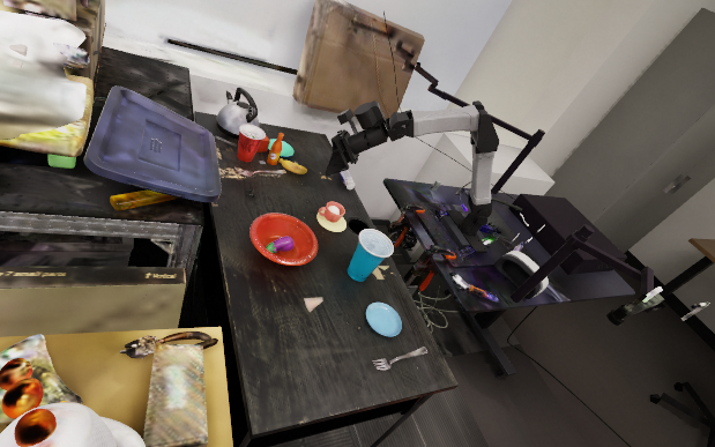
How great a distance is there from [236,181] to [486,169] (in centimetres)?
75.0

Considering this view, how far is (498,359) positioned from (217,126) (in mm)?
1720

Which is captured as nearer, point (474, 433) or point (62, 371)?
point (62, 371)

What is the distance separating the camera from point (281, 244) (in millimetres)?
994

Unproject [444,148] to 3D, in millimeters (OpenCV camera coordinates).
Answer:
(483, -419, 2220)

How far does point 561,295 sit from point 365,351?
2.860ft

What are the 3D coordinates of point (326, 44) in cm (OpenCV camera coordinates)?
(-12.6, -72.2, 159.9)

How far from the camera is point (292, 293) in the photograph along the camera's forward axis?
941 mm

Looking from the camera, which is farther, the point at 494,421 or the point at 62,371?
the point at 494,421

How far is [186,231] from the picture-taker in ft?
2.874

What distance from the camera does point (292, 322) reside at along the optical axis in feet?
2.895

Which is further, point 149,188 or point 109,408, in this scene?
point 149,188

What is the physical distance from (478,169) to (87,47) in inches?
42.88

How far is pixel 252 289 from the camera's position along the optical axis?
902 millimetres

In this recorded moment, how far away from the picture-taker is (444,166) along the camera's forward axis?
2215 mm

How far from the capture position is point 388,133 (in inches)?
43.74

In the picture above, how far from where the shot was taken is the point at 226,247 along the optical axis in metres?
0.959
